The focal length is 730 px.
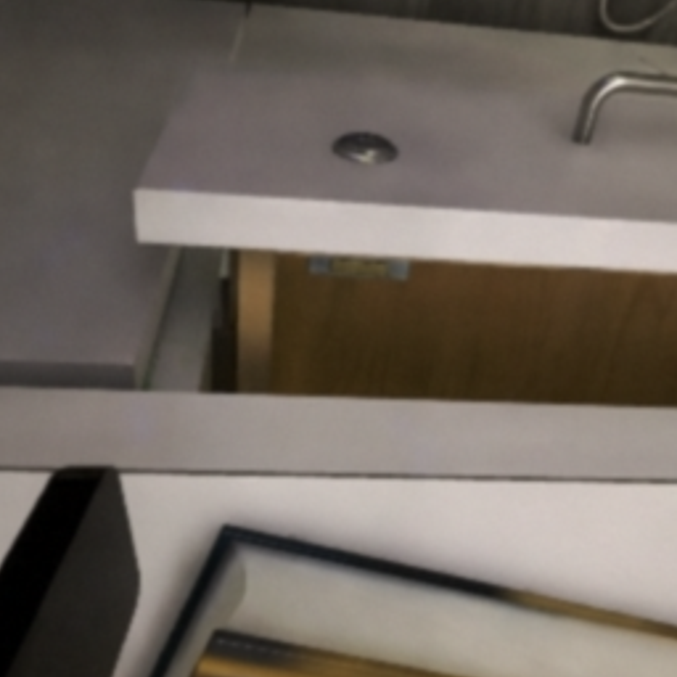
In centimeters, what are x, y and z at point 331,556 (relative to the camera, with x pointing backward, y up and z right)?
(-23.6, -7.0, -0.2)

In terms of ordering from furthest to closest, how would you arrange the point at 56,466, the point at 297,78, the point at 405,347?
1. the point at 405,347
2. the point at 297,78
3. the point at 56,466

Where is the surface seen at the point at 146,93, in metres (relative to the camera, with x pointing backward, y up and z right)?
(-0.519, 0.176, -0.137)

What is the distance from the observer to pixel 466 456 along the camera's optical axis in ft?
0.772

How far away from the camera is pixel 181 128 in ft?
0.887

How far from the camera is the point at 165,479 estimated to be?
22.0 centimetres

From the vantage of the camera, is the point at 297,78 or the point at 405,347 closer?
the point at 297,78

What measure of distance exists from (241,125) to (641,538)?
0.208 metres

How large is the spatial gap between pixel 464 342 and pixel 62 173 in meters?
0.233

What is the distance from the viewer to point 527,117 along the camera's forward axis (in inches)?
12.75

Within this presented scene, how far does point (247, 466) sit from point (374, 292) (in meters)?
0.166

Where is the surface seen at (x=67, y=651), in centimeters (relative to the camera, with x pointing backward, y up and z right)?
(-7.4, -3.1, -2.7)

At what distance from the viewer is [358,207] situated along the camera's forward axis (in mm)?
229

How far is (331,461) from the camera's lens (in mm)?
228

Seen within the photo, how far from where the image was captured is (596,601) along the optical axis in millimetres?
266

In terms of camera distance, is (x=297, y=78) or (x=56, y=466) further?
(x=297, y=78)

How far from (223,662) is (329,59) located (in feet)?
1.861

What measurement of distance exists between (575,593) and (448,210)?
0.476 feet

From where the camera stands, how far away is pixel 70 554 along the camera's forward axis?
0.075 meters

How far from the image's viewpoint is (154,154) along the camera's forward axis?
24.6cm

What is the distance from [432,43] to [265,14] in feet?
0.626

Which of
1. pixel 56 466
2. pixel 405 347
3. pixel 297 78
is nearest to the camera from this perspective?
pixel 56 466
